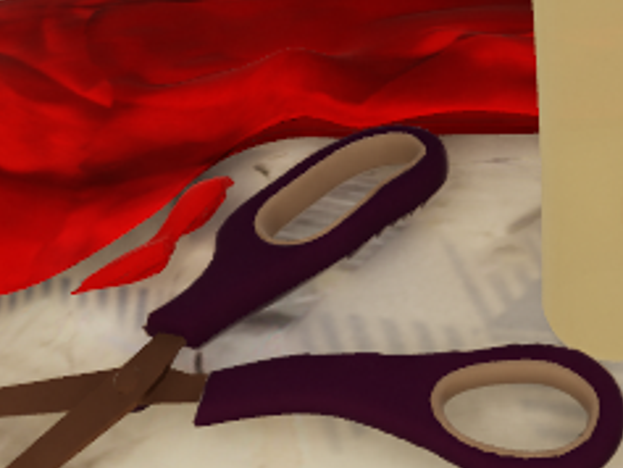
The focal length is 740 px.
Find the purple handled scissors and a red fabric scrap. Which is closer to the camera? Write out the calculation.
Purple handled scissors: pixel (411, 398), depth: about 15.1 cm
Red fabric scrap: pixel (187, 206), depth: about 21.4 cm
Depths: 15.1 < 21.4
Closer: purple handled scissors
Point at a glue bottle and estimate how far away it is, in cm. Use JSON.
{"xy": [621, 122], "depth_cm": 11.7}
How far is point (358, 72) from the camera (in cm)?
24.3
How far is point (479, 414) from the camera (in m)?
0.16
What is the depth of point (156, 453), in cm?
16.0
